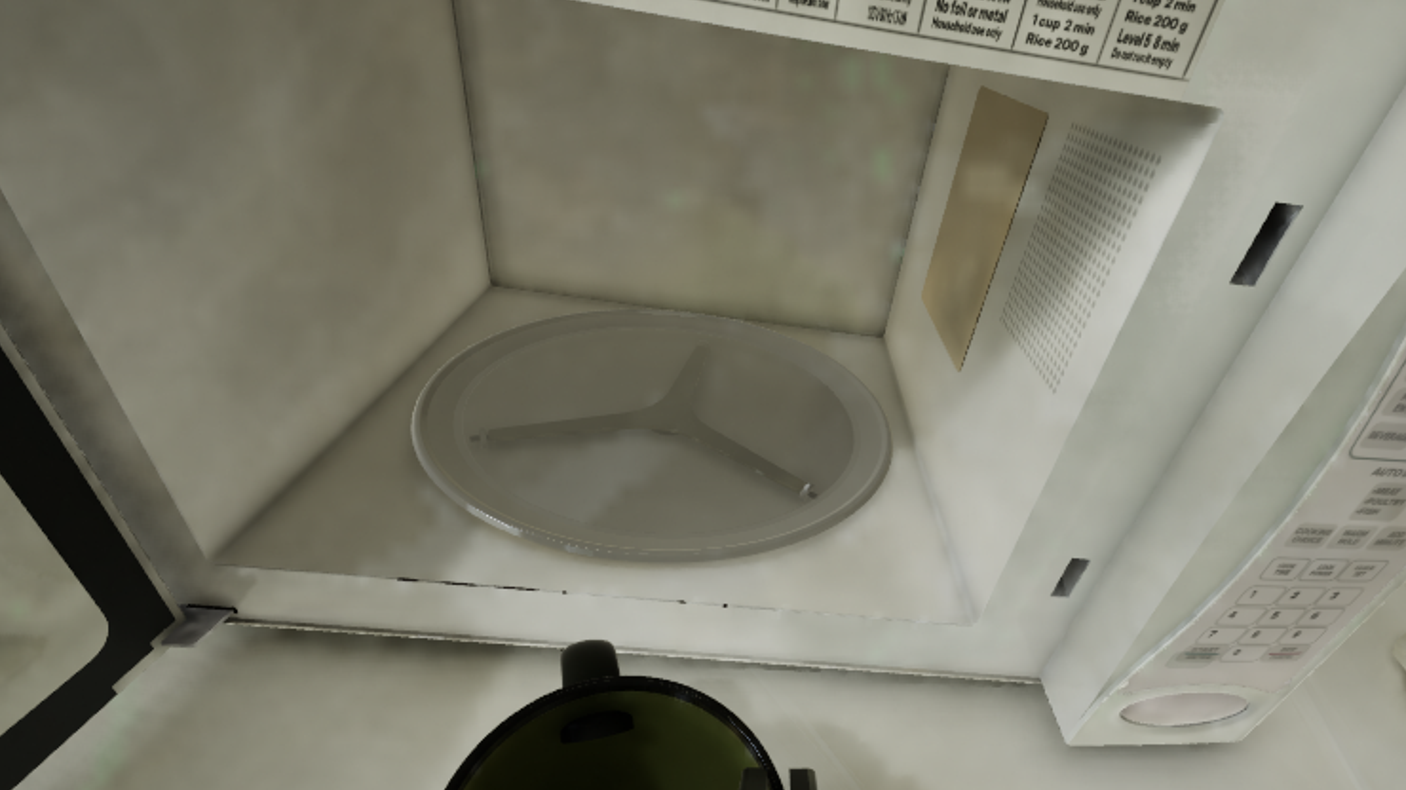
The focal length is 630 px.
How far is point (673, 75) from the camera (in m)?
0.46
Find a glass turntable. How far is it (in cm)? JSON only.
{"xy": [608, 428], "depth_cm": 39.6}
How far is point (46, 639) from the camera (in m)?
0.23
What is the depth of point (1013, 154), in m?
0.32
